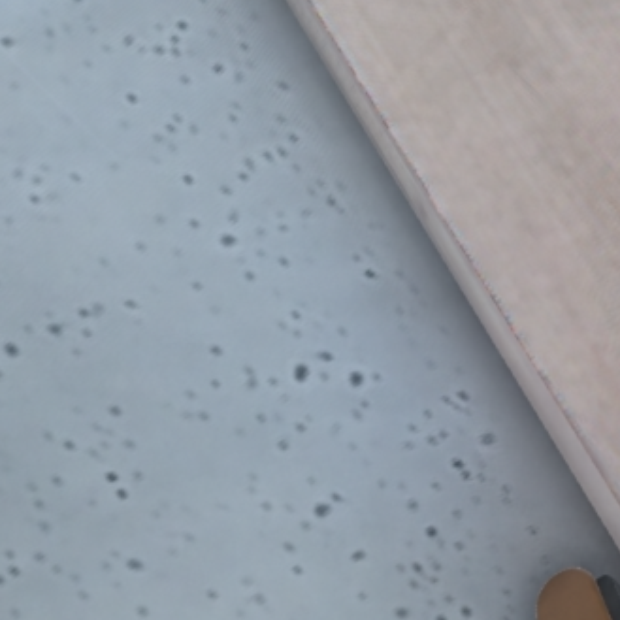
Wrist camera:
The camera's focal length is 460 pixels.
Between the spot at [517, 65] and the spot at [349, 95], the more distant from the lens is the spot at [349, 95].
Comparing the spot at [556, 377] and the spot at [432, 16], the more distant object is the spot at [432, 16].
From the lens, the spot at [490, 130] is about 4.5 in away.
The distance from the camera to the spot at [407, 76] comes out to 4.8 in.
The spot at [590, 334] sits 3.9 in from the camera.
